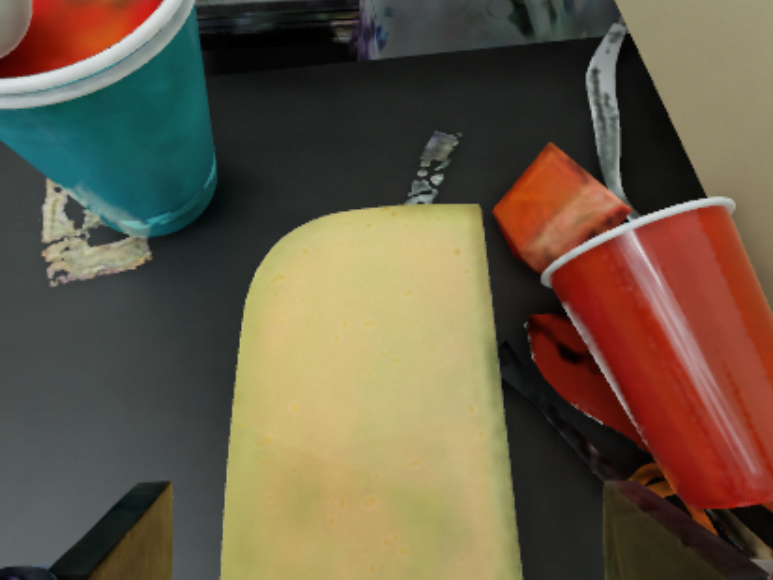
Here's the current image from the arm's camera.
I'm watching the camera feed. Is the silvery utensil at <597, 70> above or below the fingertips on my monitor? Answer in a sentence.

The silvery utensil at <597, 70> appears above the fingertips in the camera image.

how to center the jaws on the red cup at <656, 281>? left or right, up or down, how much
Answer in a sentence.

The offset is 9.6 cm right and 5.0 cm up.

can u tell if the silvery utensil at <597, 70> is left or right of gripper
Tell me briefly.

Easy: right.

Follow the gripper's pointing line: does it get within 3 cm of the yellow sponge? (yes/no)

yes

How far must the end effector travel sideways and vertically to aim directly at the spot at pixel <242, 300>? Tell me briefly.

5.5 cm left and 4.1 cm up.

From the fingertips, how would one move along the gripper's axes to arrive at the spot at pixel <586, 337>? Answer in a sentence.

The fingertips need to go 8.4 cm right, 2.8 cm up and 8.4 cm forward.

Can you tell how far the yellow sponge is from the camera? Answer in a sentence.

It's about 14.4 cm away.

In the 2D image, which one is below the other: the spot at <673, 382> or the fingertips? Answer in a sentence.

The fingertips appear below the spot at <673, 382> in the 2D image.

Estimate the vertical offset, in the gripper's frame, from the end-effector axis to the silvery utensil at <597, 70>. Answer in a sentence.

The silvery utensil at <597, 70> is 16.4 cm up.

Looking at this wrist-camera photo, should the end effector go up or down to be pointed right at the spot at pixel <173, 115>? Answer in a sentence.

It has to go up to point at the spot at pixel <173, 115>.

